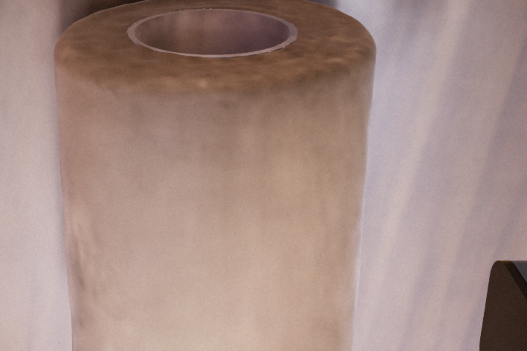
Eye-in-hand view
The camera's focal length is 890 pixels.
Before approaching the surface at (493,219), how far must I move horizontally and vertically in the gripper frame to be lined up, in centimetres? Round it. 7 centimetres right, 2 centimetres down
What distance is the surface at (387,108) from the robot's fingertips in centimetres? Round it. 7 centimetres
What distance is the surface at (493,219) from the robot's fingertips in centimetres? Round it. 9 centimetres
